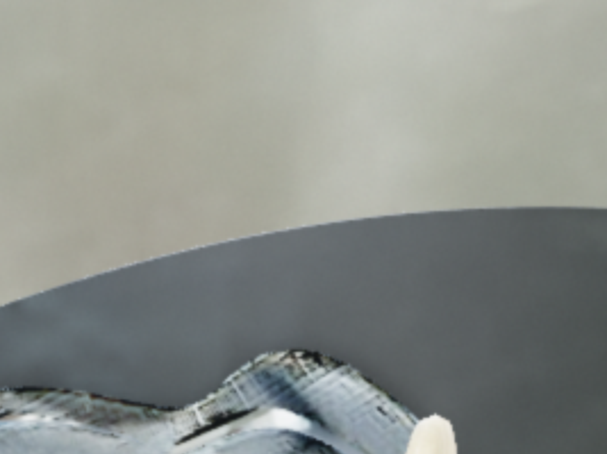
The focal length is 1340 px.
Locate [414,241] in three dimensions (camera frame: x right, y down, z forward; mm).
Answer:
(49, 6, 590)

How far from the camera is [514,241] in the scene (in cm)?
59.6

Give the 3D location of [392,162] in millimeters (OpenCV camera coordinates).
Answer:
(70, -51, 1051)

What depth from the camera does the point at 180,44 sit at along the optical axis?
87.4cm

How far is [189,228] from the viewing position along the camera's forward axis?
0.992m

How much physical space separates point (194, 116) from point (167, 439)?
0.456 m

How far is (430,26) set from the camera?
3.183 feet

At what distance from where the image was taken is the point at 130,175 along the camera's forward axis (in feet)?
3.052

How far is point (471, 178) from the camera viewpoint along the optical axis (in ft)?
3.655

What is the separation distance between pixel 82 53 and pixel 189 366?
364 mm

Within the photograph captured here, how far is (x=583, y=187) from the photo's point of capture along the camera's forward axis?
1203mm

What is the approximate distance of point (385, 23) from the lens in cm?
94.7

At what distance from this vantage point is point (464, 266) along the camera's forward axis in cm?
58.2

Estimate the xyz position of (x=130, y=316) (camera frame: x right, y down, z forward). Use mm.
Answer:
(-69, 36, 545)
